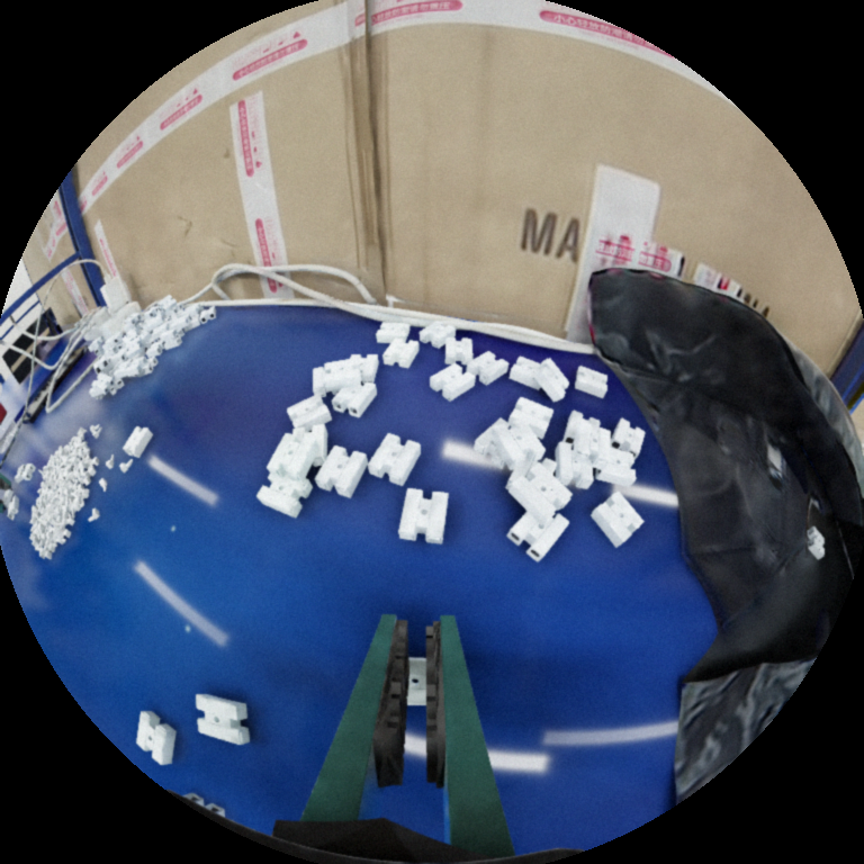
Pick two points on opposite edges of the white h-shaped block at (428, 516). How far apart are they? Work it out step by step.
True span ≈ 1.7 cm
Endpoints: (402, 513), (445, 518)
Span in pixels = √((445 − 402)² + (518 − 513)²) = 43 px
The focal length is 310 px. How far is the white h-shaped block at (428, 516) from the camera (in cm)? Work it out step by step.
Distance = focal length × true span / span in pixels = 310 × 1.7 / 43 = 12.3 cm
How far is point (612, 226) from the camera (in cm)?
14.6
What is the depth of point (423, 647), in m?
0.092
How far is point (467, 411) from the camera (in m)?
0.168
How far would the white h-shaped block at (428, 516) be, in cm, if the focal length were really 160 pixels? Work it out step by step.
Distance = focal length × true span / span in pixels = 160 × 1.7 / 43 = 6.3 cm
